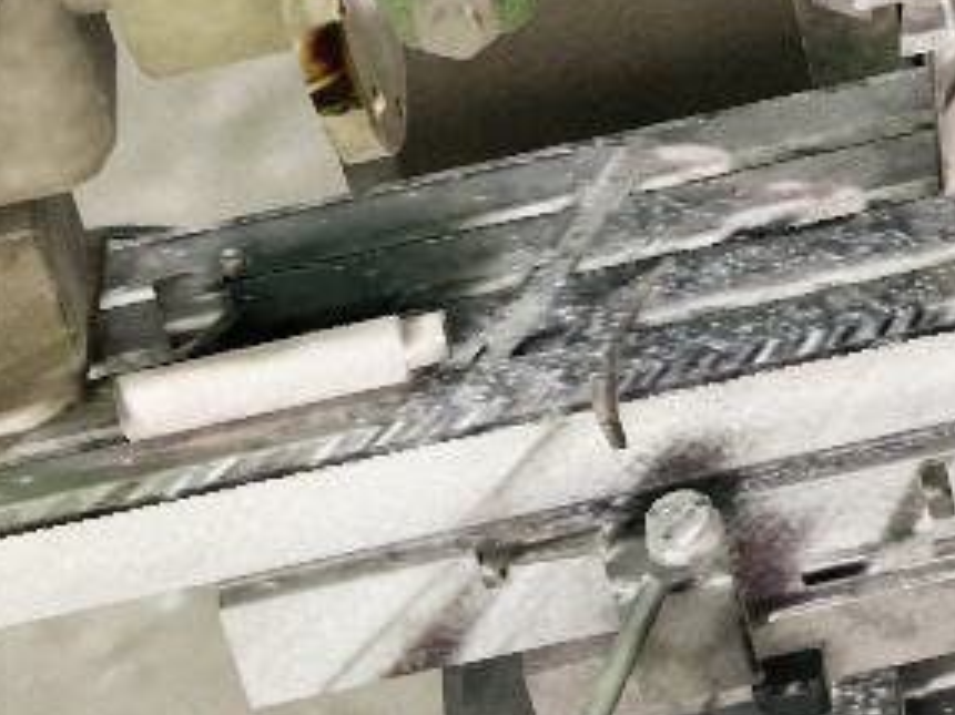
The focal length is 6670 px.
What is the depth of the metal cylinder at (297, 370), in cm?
378.6
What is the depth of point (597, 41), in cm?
412.3
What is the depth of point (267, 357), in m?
3.788
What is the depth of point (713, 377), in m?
3.777
